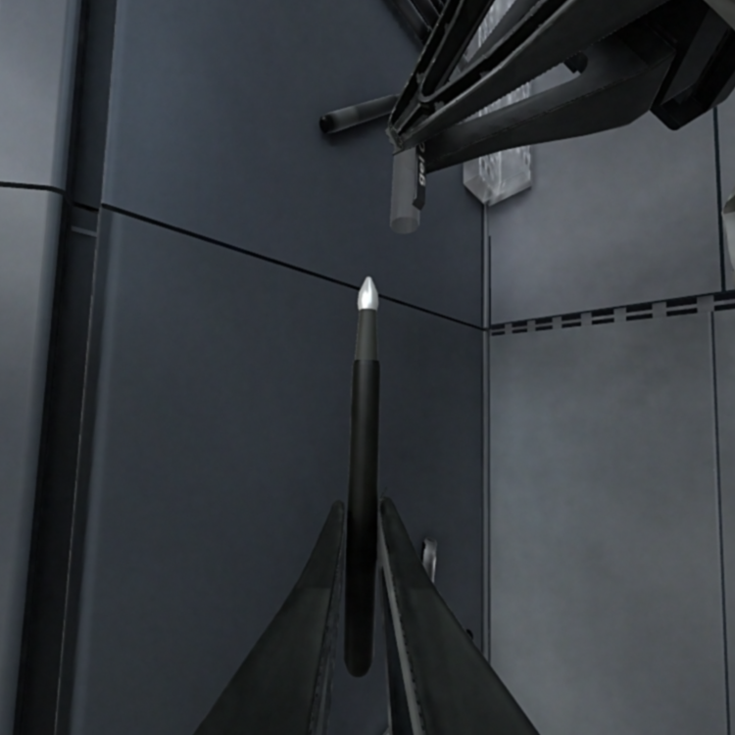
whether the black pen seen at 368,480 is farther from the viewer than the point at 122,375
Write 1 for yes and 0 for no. 0
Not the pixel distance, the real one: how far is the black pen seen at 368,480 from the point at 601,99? They're about 14.3 centimeters apart.
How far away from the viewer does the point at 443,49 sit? The depth is 8.2 centimeters.
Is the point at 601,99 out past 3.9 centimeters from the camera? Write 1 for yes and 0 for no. 1
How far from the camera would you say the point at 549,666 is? 27.0 centimeters or so.
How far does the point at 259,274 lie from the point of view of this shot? It's 14.4 centimeters away.
